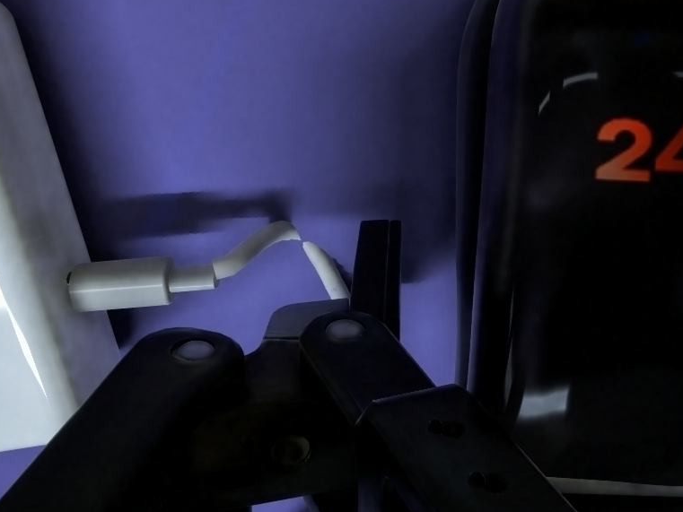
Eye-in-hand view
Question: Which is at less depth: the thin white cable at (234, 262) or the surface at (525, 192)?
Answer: It's the surface at (525, 192).

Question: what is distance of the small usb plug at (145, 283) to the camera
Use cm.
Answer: I'd estimate 15.7 cm.

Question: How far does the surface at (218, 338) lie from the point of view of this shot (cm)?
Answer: It's 11.8 cm away.

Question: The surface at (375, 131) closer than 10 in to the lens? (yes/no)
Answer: Yes.

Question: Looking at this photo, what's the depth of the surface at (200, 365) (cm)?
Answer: I'd say 11.3 cm.

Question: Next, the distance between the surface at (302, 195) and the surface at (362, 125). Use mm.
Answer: I'd say 17 mm.

